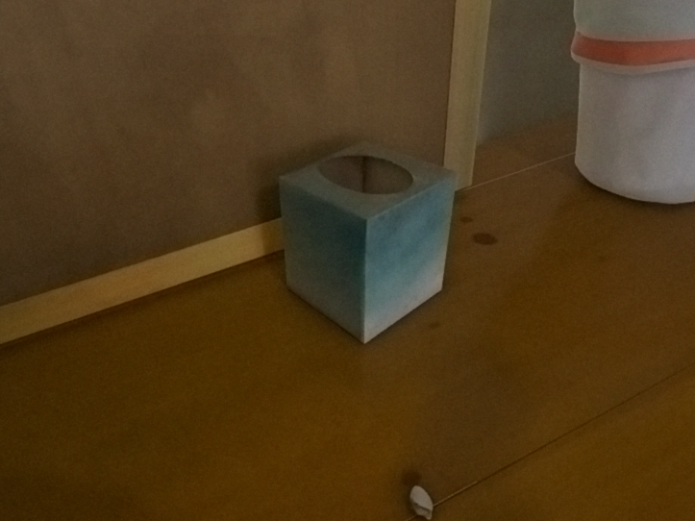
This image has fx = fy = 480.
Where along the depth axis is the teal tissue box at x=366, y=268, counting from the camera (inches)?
Somewhere near 15.9 in.

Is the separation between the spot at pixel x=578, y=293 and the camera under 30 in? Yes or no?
Yes

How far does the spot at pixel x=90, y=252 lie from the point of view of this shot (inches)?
I'd estimate 16.9 in.

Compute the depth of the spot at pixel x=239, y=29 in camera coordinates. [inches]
Around 16.4 in.

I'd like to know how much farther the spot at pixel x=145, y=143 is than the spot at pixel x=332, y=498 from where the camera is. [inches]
The spot at pixel x=145, y=143 is farther by 3.0 in.

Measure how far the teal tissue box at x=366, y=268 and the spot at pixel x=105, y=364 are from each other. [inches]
That's roughly 9.9 in.

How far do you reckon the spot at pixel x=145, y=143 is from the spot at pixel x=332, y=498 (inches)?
Around 12.9 in.

